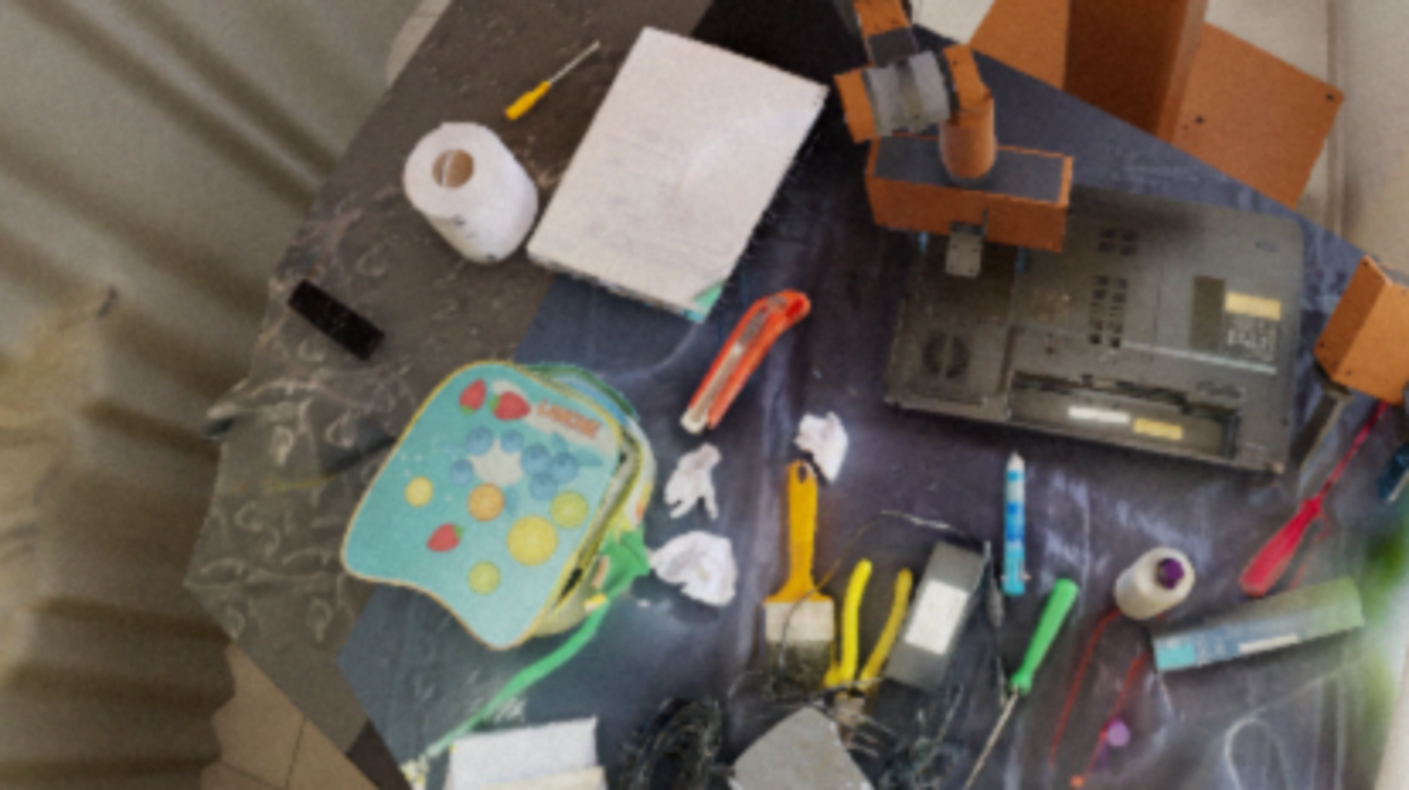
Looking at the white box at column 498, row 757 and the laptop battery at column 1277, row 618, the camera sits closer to the laptop battery.
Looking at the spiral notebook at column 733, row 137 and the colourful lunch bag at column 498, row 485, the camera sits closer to the colourful lunch bag.
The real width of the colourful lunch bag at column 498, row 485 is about 0.254 meters.
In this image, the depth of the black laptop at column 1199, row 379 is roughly 0.890 meters.
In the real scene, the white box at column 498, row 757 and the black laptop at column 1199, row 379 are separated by 0.731 meters, point to point.
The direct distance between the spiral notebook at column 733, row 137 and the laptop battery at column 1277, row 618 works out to 0.697 meters.
